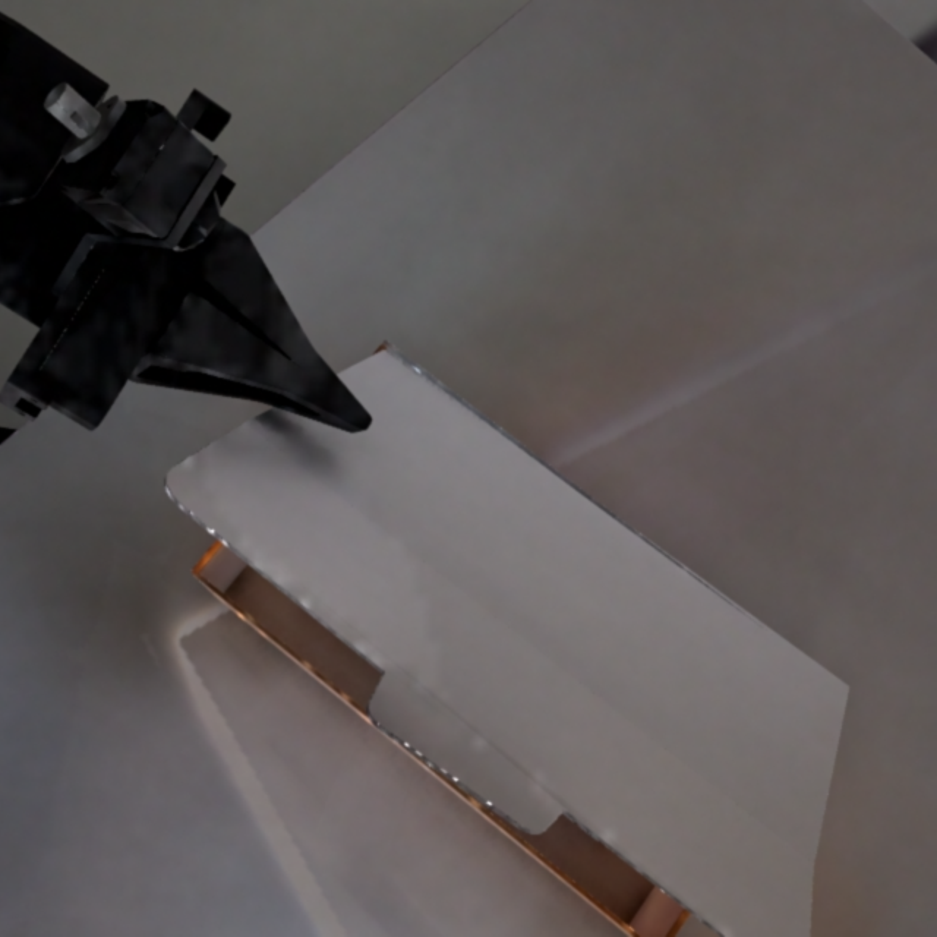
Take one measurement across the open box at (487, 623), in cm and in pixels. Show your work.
True size ≈ 21.8 cm
Opposite edges: (229, 430), (813, 867)
Size in pixels = √((813 − 229)² + (867 − 430)²) = 729 px
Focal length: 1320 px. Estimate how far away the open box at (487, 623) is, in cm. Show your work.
Depth = focal length × true size ÷ size in pixels = 1320 × 21.8 ÷ 729 = 39.5 cm
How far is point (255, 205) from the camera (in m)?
1.401
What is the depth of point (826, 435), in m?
0.586
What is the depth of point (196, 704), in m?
0.555
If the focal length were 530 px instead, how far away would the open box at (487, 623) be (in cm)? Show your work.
Depth = focal length × true size ÷ size in pixels = 530 × 21.8 ÷ 729 = 15.8 cm
